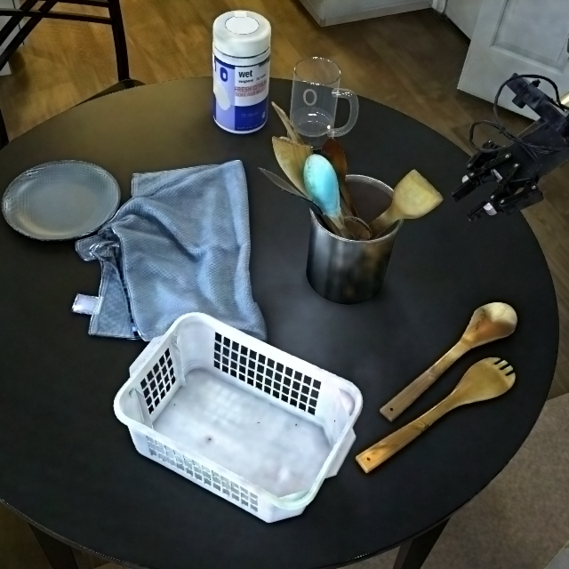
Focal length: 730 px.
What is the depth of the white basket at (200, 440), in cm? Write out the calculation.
Real size ≈ 30.0 cm
Edge pixels: (136, 359), (339, 468)
Size in the image = √((339 − 136)² + (468 − 359)²) = 230 px
Distance from the camera = focal length × real size ÷ size in the image = 730 × 30.0 ÷ 230 = 95.2 cm
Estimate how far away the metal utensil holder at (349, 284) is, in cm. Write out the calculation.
Real size ≈ 12.9 cm
Edge pixels: (307, 254), (388, 263)
Size in the image = √((388 − 307)² + (263 − 254)²) = 81 px
Distance from the camera = focal length × real size ÷ size in the image = 730 × 12.9 ÷ 81 = 116.3 cm
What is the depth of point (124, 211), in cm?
124.5
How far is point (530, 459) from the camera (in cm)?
186.3
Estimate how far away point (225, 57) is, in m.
1.317
